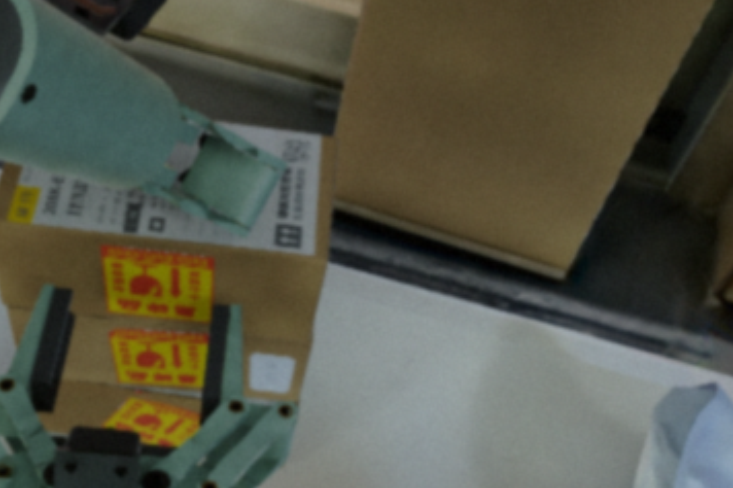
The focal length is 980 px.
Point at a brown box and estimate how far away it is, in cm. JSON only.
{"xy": [81, 355], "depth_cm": 49.0}
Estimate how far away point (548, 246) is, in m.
0.638
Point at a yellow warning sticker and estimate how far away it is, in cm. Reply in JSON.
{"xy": [176, 283], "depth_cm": 43.9}
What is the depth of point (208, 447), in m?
0.371
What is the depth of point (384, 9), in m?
0.535
